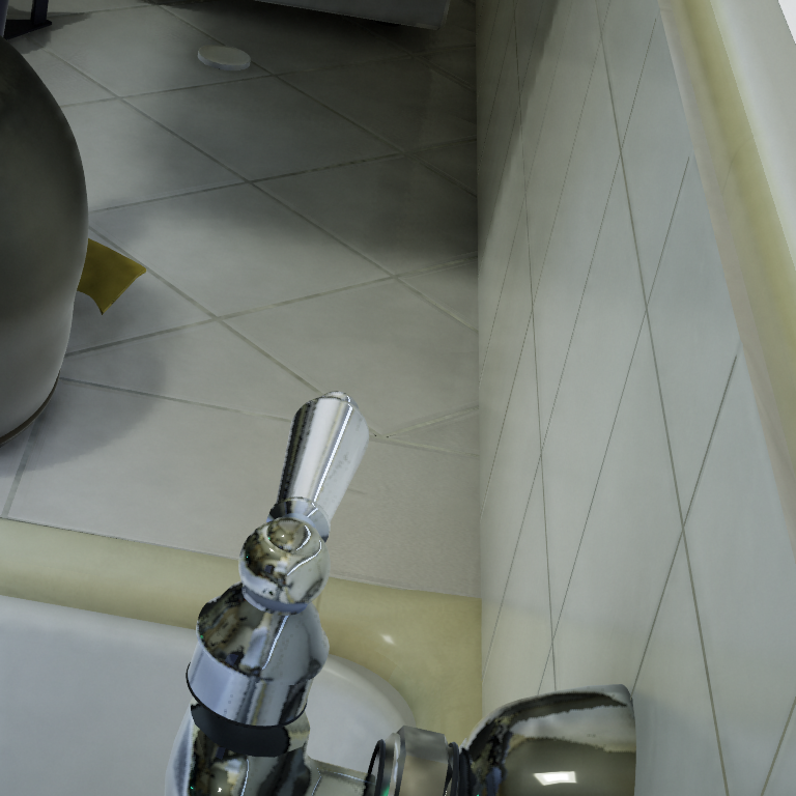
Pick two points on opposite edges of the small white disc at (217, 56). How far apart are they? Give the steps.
Physical span ≈ 3.0 cm
Endpoints: (198, 53), (250, 62)
Apparent span = √((250 - 198)² + (62 - 53)²) = 53 px
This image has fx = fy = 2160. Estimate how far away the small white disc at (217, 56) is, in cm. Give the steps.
Distance from the camera = focal length · physical span / apparent span = 2160 · 3.0 / 53 = 122.3 cm
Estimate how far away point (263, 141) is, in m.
1.14
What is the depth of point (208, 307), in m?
0.97
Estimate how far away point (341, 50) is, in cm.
128.3
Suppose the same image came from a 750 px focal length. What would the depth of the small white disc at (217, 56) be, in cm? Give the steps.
Distance from the camera = focal length · physical span / apparent span = 750 · 3.0 / 53 = 42.5 cm
